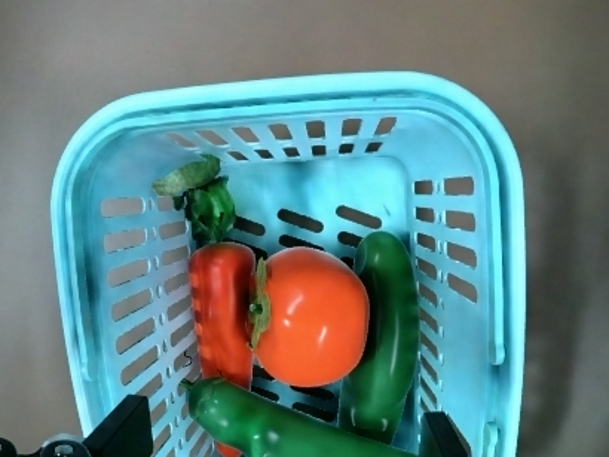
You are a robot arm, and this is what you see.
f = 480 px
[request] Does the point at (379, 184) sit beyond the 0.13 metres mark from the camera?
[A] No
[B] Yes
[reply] [B]
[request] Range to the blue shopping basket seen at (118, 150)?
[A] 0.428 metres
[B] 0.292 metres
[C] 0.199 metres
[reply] [C]
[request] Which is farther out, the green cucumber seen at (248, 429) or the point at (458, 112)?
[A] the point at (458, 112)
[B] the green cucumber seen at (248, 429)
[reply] [B]
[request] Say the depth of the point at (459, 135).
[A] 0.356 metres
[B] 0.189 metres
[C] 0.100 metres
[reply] [B]
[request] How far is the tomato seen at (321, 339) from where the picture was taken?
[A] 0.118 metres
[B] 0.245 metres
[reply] [B]
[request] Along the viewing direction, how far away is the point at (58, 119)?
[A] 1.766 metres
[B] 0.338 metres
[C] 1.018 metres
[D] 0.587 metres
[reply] [B]
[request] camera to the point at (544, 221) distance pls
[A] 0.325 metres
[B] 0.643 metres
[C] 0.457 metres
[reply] [A]
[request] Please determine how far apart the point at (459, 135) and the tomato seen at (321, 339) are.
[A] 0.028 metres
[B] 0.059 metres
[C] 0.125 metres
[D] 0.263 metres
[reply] [C]
